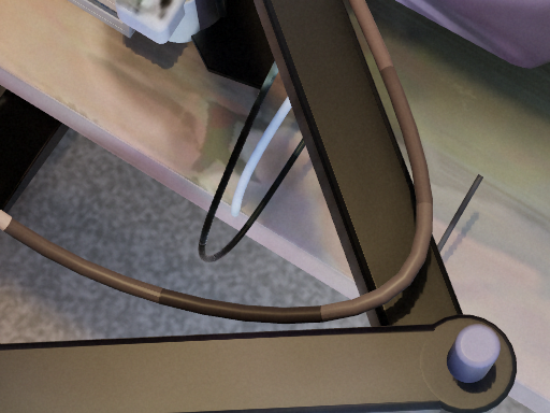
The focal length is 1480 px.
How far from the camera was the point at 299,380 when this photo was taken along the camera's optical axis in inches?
14.62

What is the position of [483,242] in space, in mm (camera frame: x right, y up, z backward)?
(107, -18, -756)

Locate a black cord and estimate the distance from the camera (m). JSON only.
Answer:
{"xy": [210, 216], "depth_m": 0.627}

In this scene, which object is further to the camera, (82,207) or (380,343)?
(82,207)

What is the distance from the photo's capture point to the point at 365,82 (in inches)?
16.55

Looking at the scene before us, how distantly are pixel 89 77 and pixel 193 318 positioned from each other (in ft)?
2.29

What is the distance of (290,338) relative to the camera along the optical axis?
0.38 metres

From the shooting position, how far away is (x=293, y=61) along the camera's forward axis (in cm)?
42.2

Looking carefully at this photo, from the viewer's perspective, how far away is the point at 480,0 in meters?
0.73

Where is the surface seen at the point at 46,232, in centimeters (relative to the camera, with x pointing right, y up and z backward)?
(-22.9, -2.6, -148.2)

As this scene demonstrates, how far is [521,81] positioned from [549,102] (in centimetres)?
1.9

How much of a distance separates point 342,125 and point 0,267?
109.7 centimetres

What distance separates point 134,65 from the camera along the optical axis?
785 millimetres

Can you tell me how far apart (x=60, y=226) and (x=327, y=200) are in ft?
3.55

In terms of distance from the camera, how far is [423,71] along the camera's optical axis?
784mm

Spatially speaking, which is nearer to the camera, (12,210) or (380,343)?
(380,343)

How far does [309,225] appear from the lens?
758 millimetres

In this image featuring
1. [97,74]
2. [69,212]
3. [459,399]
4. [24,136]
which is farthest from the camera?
[69,212]
